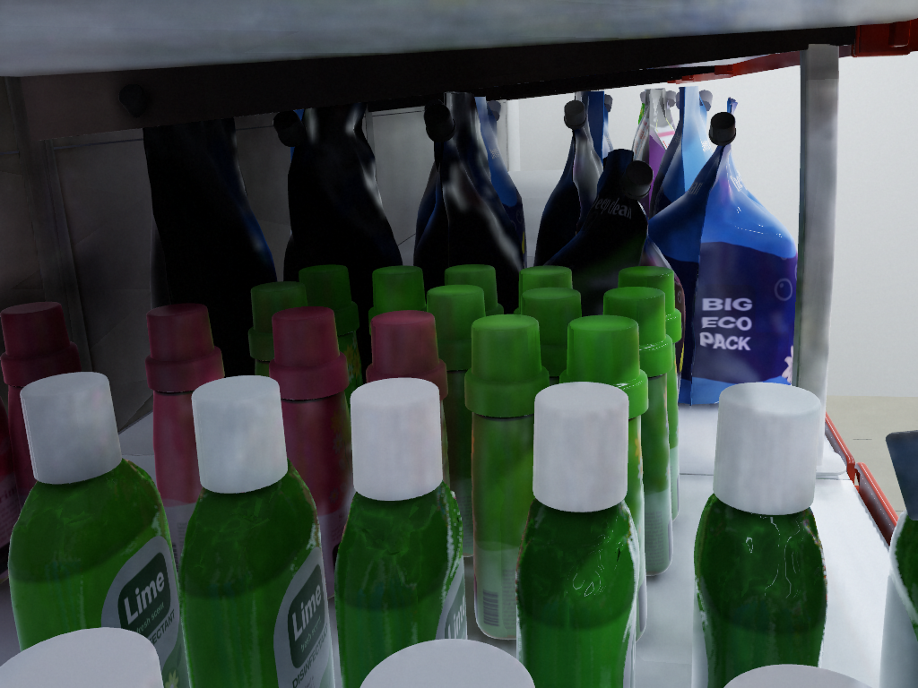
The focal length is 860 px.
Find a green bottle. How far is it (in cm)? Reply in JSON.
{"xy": [591, 584], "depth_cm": 25.9}
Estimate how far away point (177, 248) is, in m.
0.651
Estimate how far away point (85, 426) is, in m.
0.307
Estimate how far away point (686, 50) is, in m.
0.538
